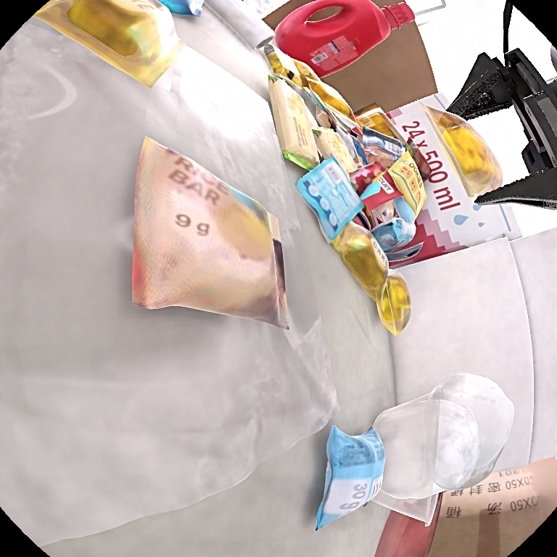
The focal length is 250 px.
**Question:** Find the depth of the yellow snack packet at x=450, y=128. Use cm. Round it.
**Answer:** 12 centimeters

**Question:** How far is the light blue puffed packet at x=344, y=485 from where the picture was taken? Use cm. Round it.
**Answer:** 13 centimeters

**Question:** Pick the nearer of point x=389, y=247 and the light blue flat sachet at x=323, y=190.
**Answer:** The light blue flat sachet at x=323, y=190

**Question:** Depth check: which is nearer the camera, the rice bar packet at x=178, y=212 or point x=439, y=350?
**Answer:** The rice bar packet at x=178, y=212

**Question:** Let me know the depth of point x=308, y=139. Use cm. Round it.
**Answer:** 23 centimeters

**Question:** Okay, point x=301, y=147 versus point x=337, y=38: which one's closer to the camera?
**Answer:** Point x=301, y=147

